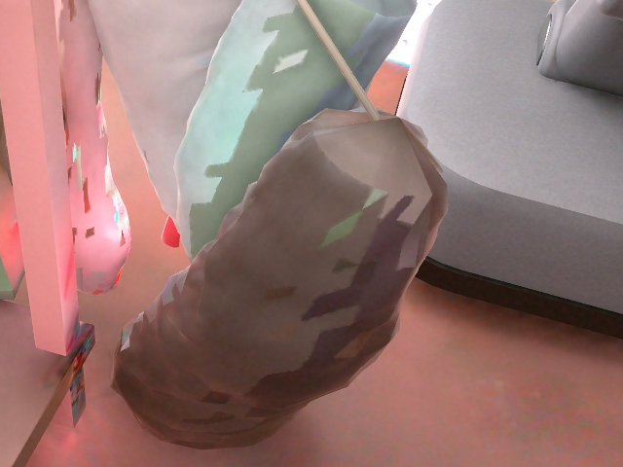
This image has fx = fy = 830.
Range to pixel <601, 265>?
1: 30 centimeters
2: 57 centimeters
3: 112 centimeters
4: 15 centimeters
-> 3
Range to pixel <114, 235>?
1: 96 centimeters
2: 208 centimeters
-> 1
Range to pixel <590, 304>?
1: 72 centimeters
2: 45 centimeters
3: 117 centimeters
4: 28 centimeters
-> 3
